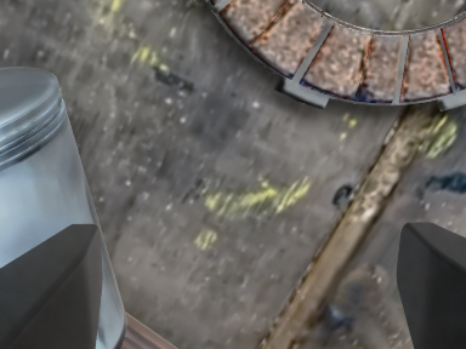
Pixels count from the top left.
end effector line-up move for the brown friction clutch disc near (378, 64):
right: 0.038m, up: 0.009m
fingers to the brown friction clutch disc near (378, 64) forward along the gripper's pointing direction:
0.082m
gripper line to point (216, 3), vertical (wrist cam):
up: 0.024m
